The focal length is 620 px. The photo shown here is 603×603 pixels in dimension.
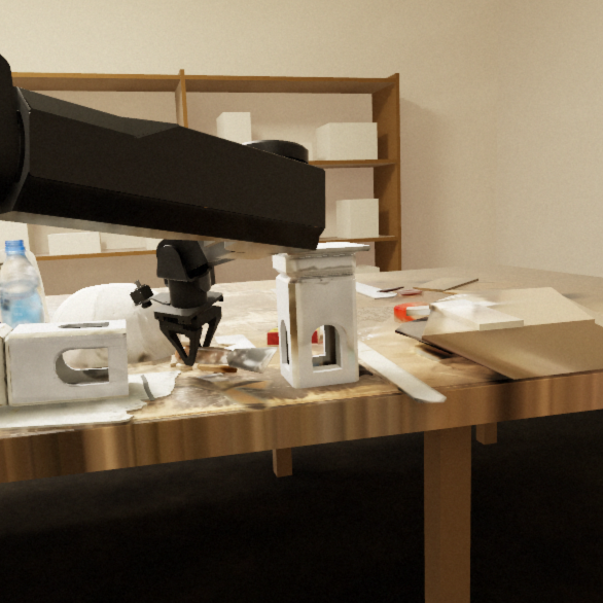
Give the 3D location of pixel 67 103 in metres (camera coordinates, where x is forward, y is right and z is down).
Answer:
(0.443, -0.168, -0.142)

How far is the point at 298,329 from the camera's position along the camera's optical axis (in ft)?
2.942

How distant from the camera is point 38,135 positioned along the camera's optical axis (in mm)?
407

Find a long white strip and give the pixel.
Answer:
[402,385]

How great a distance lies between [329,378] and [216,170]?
1.524 feet

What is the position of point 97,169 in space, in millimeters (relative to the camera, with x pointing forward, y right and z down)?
(440, -146, -94)

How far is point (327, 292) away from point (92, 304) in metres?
0.456

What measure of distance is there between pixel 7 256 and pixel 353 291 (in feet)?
1.863

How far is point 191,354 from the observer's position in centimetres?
95.5

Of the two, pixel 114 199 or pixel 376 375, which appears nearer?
pixel 114 199

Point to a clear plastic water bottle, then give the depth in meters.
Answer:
(11, 280), 0.991 meters

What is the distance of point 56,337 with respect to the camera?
84.1 cm

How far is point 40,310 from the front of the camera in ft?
3.363

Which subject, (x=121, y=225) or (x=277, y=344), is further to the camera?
(x=277, y=344)

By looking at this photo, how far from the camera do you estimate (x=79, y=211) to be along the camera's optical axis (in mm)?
447

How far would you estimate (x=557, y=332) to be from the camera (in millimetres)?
920

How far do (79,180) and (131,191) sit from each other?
43 millimetres

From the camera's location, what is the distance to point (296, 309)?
892mm

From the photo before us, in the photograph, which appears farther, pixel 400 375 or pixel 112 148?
pixel 400 375
